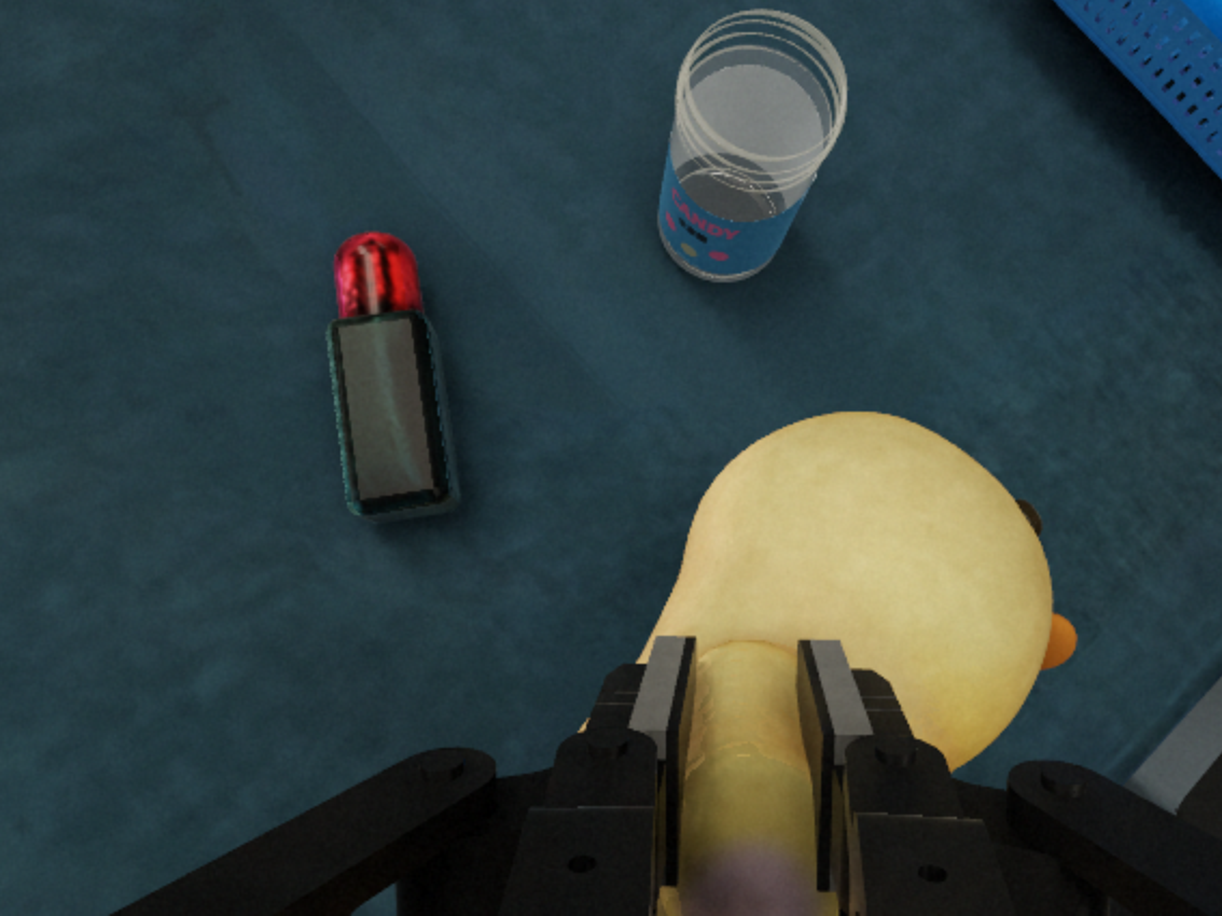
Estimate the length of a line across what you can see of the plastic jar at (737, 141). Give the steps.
Physical size ≈ 5.2 cm
Edges: (674, 110), (814, 180)
Apparent size = √((814 - 674)² + (180 - 110)²) = 157 px
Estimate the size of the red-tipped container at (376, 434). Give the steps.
Physical size ≈ 7.6 cm
Edges: (378, 312), (406, 519)
Apparent size = √((406 - 378)² + (519 - 312)²) = 209 px
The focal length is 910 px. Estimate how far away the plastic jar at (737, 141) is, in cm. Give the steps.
Depth = focal length · physical size / apparent size = 910 · 5.2 / 157 = 30.1 cm
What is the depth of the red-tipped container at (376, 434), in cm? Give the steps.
Depth = focal length · physical size / apparent size = 910 · 7.6 / 209 = 33.1 cm
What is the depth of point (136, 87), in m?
0.368
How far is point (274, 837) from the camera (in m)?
0.090
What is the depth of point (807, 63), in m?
0.414
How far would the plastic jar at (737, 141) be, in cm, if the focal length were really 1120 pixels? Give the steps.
Depth = focal length · physical size / apparent size = 1120 · 5.2 / 157 = 37.1 cm
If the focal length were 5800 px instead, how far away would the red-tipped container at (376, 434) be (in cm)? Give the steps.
Depth = focal length · physical size / apparent size = 5800 · 7.6 / 209 = 210.9 cm
